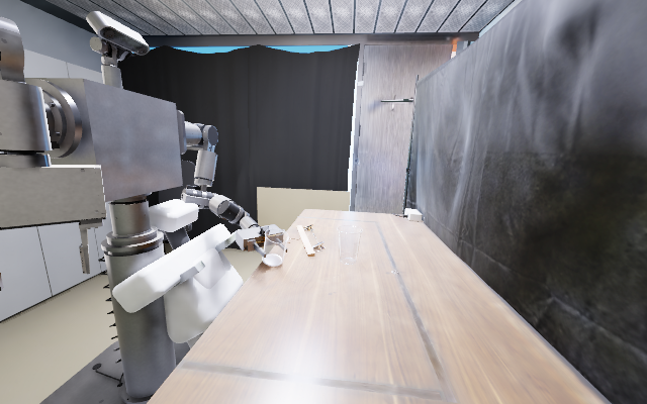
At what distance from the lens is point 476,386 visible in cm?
43.2

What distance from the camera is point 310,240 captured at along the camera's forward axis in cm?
109.3

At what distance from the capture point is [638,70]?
16.40 inches

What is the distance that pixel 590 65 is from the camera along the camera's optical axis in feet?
1.66

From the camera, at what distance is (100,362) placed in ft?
3.35

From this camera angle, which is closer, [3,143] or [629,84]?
[3,143]

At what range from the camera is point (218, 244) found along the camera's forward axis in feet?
3.56

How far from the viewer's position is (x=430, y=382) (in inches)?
17.19

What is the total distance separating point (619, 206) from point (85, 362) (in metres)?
2.37

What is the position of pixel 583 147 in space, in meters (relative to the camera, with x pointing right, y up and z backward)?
(0.540, 0.112, -0.509)

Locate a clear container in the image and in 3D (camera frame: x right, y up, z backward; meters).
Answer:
(349,244), at (0.090, -0.149, -0.853)

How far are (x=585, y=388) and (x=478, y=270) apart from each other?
413 mm

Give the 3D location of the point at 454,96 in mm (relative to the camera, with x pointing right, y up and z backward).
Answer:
(598, 483, -1122)

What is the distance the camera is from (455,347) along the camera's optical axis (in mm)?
516

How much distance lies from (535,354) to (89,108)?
1139mm

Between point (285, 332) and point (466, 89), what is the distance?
1120 millimetres

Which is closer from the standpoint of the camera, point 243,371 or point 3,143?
point 3,143

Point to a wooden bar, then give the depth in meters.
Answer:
(303, 235), 1.115 meters

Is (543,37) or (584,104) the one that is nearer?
(584,104)
